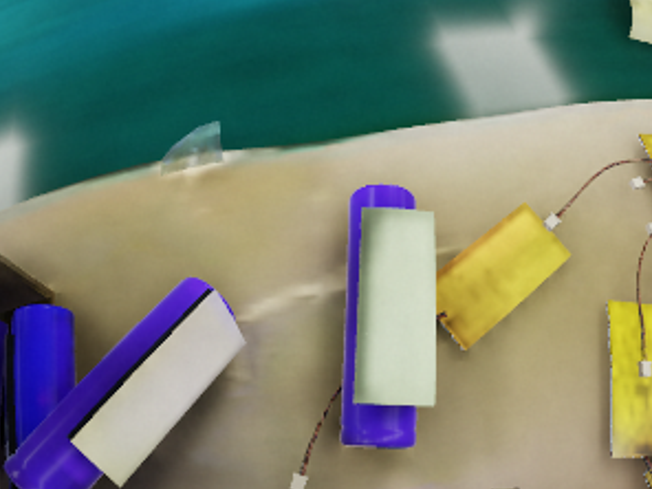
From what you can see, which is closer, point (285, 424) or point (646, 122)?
point (285, 424)

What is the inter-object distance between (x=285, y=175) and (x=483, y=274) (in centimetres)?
6.7

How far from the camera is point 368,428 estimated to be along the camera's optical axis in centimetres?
10.6

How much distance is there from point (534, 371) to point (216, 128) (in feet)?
0.410

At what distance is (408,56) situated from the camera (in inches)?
7.32

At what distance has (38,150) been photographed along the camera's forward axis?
0.170 m

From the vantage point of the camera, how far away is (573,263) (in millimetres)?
142

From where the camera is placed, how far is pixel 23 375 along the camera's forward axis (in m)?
0.106

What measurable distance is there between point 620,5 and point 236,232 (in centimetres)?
23.1

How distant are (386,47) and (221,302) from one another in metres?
0.128

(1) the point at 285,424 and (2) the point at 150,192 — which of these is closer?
(1) the point at 285,424

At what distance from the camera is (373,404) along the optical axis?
0.106 meters

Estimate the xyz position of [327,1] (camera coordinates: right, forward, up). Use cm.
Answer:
(0.1, 19.9, 10.7)

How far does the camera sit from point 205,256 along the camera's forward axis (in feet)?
0.465

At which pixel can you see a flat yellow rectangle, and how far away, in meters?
[503, 276], 0.138 meters

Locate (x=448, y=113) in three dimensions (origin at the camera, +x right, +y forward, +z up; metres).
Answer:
(0.045, 0.175, 0.049)

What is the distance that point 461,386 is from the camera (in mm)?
127

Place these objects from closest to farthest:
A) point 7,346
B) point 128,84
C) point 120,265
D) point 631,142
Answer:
point 7,346 → point 120,265 → point 631,142 → point 128,84
